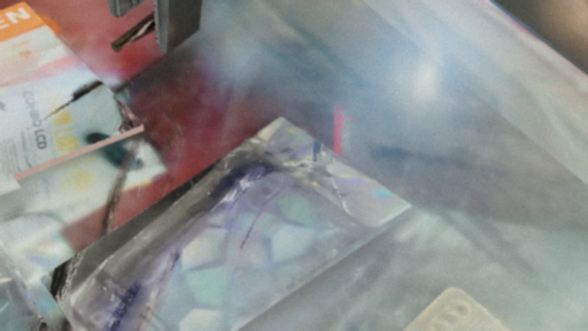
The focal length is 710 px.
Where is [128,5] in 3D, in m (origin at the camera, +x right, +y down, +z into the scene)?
(-0.082, -0.079, 0.352)

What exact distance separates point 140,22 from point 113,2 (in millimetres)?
16

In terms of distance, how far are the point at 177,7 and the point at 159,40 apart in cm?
2.6

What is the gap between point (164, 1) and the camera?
1.038ft

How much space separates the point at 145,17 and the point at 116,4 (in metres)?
0.015

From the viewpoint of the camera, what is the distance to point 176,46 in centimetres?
34.8

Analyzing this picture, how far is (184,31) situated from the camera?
34.5 centimetres

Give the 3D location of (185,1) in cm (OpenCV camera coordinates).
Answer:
(-5.0, -7.5, 32.6)

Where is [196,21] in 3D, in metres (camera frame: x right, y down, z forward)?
(-0.047, -0.070, 0.348)

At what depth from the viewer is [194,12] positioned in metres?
0.340

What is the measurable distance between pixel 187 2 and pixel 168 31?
0.053ft

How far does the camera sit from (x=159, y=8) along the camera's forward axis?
32.3 cm

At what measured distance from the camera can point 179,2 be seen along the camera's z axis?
323 mm

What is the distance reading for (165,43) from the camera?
0.338 meters

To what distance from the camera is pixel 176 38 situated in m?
0.342

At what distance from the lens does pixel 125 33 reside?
0.344 meters
